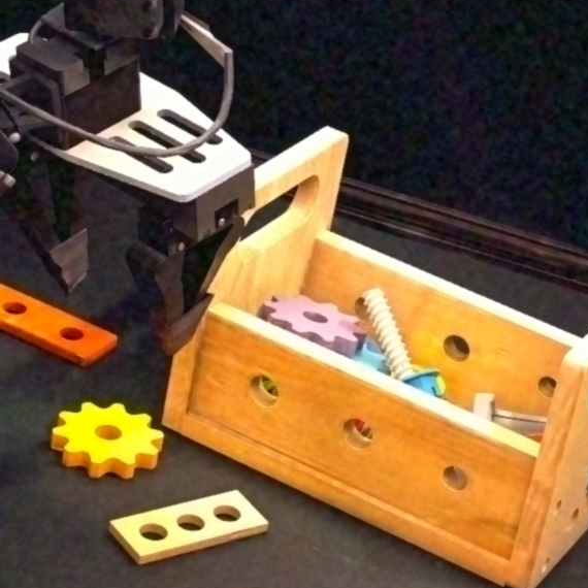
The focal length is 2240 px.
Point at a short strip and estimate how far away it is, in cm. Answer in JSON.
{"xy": [155, 550], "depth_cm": 102.0}
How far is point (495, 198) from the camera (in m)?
1.350
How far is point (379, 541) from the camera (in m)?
1.070
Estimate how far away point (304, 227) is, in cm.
115.3
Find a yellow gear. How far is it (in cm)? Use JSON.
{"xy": [79, 439], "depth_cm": 107.9}
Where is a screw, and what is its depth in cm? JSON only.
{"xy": [396, 361], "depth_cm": 110.7}
